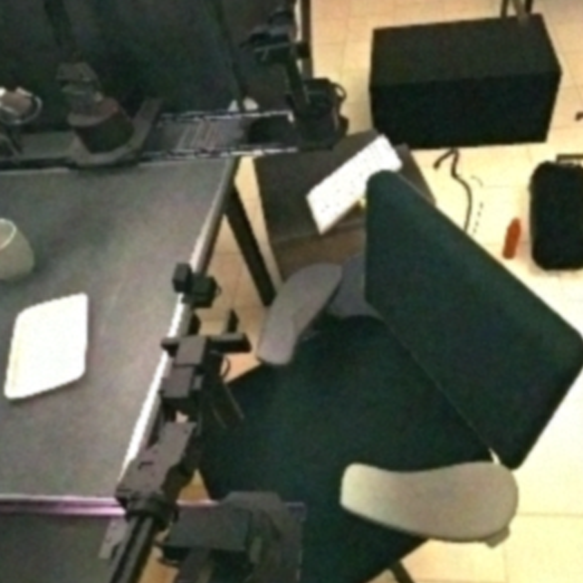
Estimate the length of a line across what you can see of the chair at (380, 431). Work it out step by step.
Physical size ≈ 56.5 cm
Endpoints: (260, 335), (509, 534)
Apparent size = √((509 − 260)² + (534 − 335)²) = 319 px
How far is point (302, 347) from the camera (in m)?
1.127
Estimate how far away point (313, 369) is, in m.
1.089
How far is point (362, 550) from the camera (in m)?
0.862
